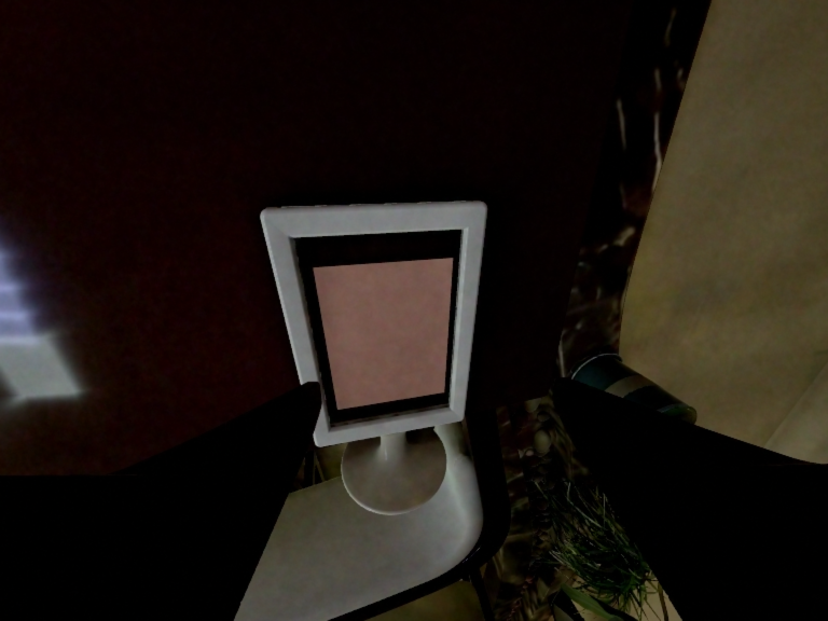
<question>Where does the surface at (24,357) sit laterally compared with the fingertips? Round it.</question>
<answer>Left by 21 centimeters.</answer>
<question>How far is the surface at (187,81) from where the fingertips are? Round it.</question>
<answer>16 centimeters.</answer>
<question>Determine the vertical component, in the gripper camera image, of the white sign holder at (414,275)'s offset from the gripper's pointing line. Round it.</question>
<answer>Up by 3 centimeters.</answer>
<question>Along the gripper's axis, how far is the white sign holder ahead of the jaws? Round it.</question>
<answer>8 centimeters.</answer>
